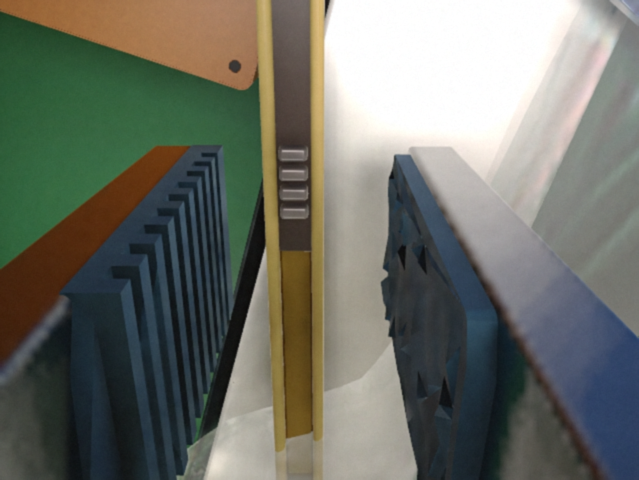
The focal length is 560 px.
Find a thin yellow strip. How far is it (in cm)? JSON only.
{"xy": [299, 346], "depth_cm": 11.1}
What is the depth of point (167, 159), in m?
0.07
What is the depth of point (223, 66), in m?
0.56
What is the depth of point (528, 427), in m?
0.03
